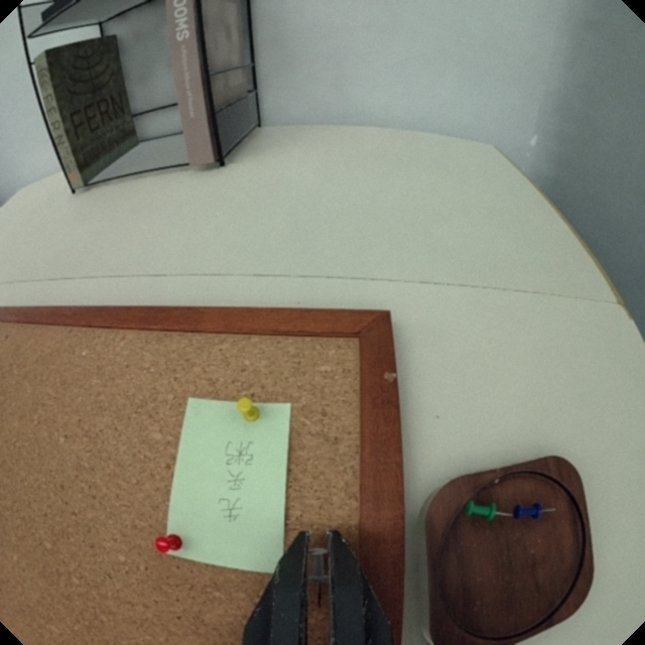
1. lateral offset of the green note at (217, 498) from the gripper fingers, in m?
Left: 0.043 metres.
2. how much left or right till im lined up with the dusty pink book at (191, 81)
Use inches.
Left: 5.9 inches.
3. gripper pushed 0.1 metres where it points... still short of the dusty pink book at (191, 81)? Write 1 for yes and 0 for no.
1
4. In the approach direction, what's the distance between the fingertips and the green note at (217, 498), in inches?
~0.7 inches.
